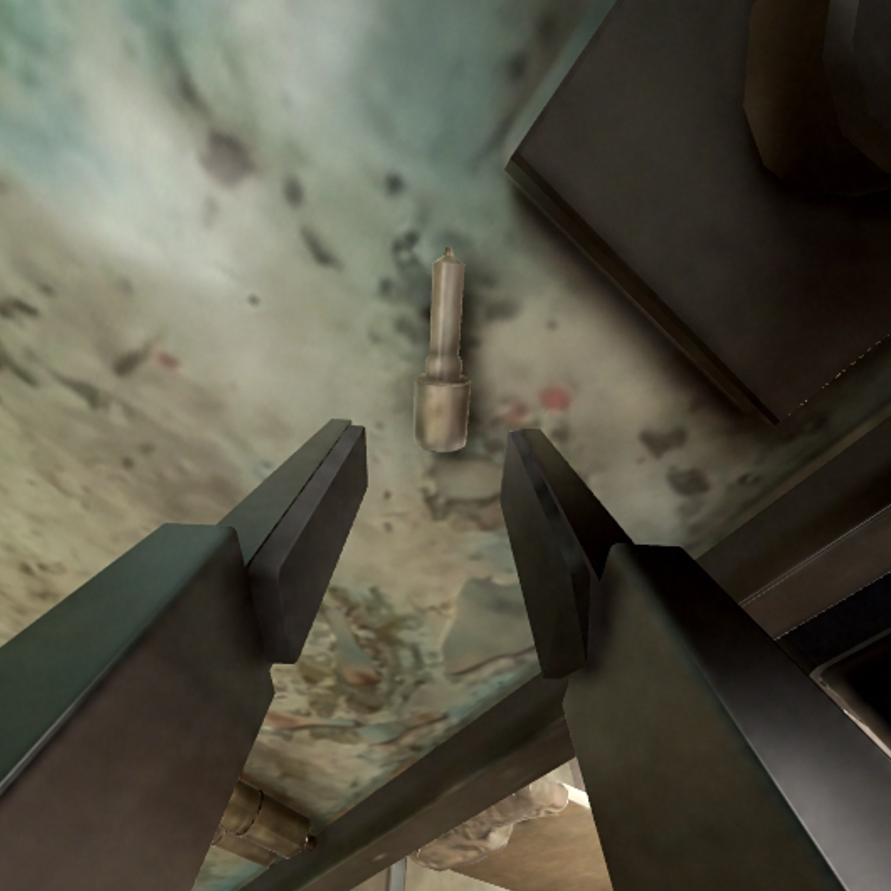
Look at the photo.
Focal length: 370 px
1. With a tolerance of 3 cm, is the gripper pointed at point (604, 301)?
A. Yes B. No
B
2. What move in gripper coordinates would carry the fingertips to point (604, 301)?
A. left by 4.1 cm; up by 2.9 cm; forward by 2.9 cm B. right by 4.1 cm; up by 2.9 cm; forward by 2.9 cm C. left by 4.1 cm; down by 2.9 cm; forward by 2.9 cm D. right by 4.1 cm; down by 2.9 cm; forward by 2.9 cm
B
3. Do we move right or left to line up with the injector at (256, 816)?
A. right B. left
B
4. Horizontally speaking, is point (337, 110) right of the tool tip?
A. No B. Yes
A
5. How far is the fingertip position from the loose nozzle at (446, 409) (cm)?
1.6 cm.
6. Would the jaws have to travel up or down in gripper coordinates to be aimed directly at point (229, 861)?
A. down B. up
A
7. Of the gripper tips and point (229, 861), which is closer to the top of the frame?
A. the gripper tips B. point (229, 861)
A
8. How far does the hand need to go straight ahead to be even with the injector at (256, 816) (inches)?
0.6 in.
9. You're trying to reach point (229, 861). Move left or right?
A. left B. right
A
